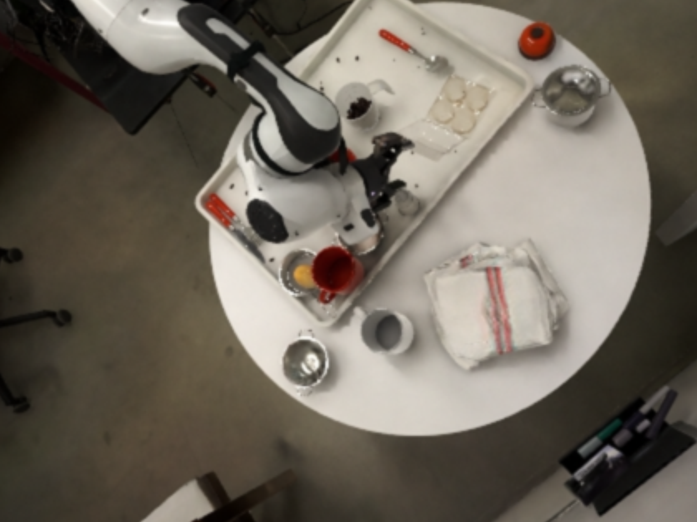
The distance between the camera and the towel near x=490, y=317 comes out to nine hundred forty-six millimetres.
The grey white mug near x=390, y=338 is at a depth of one thousand seventy millimetres.
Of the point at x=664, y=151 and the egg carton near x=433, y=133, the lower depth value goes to the egg carton near x=433, y=133.
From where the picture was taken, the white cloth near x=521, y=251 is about nine hundred seventy-seven millimetres away.
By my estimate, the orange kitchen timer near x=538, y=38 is one thousand forty-five millimetres from the camera.
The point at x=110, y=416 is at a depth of two thousand one hundred five millimetres.
